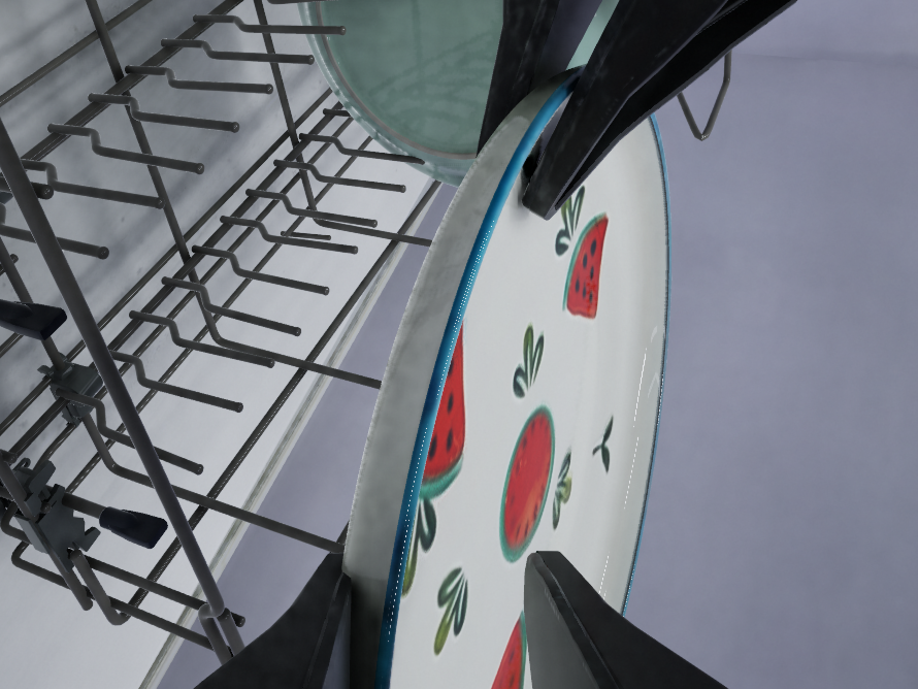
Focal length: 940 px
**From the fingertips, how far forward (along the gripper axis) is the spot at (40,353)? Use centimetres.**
28.1

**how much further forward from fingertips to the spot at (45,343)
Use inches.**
9.0

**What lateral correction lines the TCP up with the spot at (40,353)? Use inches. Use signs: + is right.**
-7.0

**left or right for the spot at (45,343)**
left

